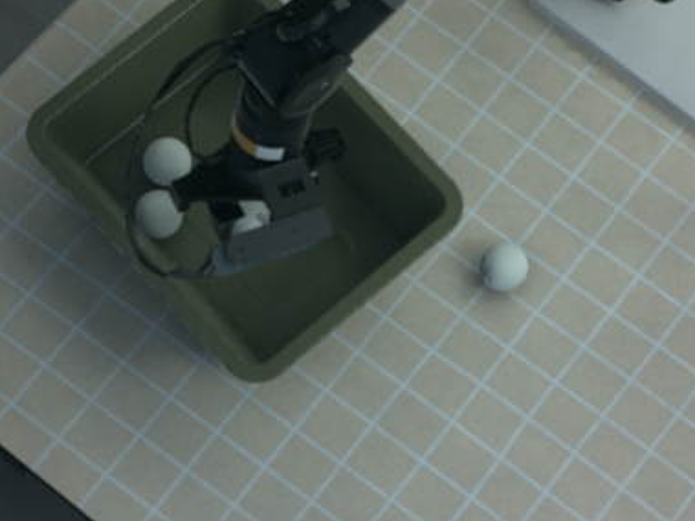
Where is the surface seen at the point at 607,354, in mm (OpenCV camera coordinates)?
(217, 79, 1985)

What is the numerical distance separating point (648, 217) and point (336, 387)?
0.31 m

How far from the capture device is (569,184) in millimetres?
2032

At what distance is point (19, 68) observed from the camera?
6.713 ft

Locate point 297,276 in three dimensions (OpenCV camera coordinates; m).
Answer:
(-0.042, 0.013, 1.990)

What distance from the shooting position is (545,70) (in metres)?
2.06

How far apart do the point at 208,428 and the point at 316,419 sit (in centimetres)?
9.0

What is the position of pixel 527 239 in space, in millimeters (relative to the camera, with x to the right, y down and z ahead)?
(152, -18, 2015)

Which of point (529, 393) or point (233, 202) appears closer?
point (233, 202)

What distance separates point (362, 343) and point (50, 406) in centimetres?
26.4

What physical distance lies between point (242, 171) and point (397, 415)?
0.28 meters

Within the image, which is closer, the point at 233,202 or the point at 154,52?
the point at 233,202

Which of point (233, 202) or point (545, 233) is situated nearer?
point (233, 202)

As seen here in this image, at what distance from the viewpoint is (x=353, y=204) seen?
6.613 feet

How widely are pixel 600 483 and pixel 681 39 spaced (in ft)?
1.31

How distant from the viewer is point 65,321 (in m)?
1.98

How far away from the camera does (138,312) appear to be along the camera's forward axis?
1.98 m

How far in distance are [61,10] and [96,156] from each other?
89.3 cm

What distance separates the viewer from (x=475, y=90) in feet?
6.75

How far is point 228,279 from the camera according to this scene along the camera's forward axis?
1988 millimetres

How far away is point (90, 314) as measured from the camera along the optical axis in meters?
1.98
